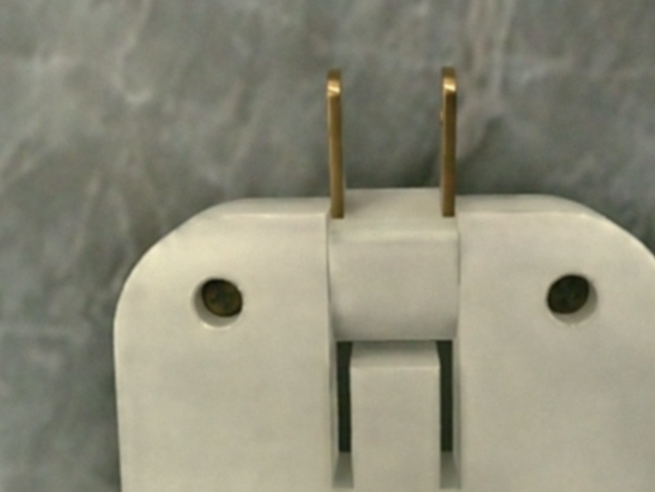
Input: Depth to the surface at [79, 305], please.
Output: 133 mm
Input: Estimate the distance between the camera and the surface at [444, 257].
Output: 112 mm
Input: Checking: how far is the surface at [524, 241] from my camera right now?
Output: 112 mm
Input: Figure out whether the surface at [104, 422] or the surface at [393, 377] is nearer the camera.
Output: The surface at [393, 377]
